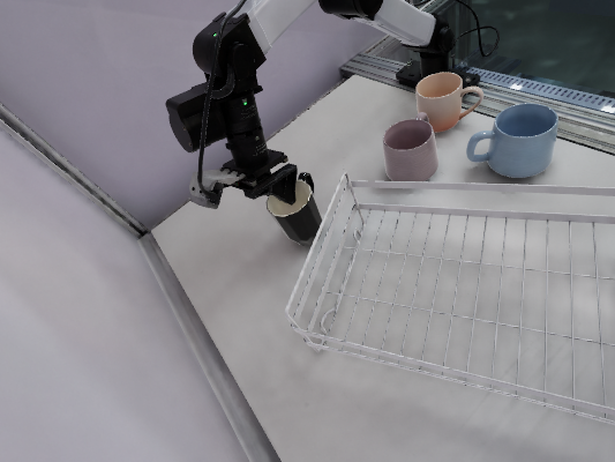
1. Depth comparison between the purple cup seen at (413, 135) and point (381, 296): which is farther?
purple cup seen at (413, 135)
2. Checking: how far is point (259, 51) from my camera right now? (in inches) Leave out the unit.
17.8
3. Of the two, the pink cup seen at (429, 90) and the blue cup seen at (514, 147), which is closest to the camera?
blue cup
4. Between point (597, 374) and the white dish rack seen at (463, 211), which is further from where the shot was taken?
white dish rack seen at (463, 211)
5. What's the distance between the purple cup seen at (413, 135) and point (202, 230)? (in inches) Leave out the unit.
20.0
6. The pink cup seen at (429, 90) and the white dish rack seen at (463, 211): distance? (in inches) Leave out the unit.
13.4
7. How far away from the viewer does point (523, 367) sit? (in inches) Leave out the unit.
17.0
